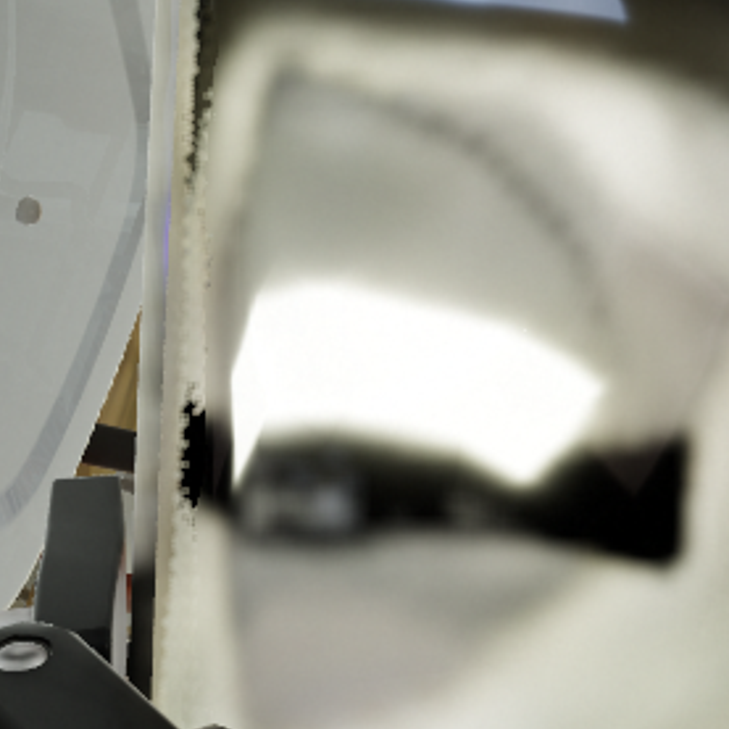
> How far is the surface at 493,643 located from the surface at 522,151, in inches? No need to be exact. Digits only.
2
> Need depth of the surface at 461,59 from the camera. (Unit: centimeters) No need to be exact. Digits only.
16
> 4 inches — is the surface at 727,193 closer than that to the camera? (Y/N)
N
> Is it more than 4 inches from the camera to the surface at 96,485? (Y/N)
Y
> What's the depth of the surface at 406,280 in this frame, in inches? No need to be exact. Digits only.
6
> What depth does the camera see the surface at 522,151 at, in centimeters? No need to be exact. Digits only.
16
